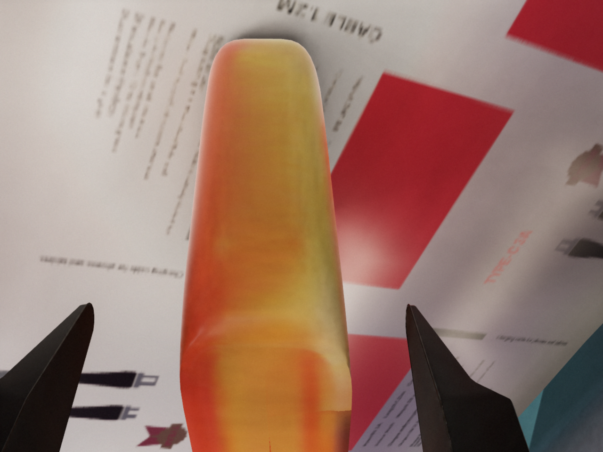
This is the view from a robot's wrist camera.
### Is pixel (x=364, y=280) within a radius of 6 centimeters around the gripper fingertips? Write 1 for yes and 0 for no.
0

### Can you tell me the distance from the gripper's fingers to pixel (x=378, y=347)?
17.0 centimeters.

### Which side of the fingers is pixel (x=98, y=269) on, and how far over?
6.0 centimeters left.

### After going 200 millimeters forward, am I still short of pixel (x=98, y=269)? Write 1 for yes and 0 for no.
0

